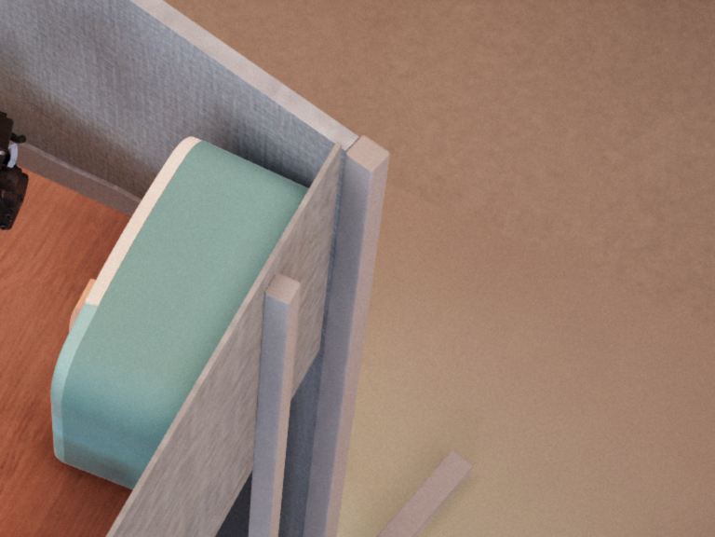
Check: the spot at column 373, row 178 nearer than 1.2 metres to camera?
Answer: no
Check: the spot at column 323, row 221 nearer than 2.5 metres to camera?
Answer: yes
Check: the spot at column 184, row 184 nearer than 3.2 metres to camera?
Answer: yes
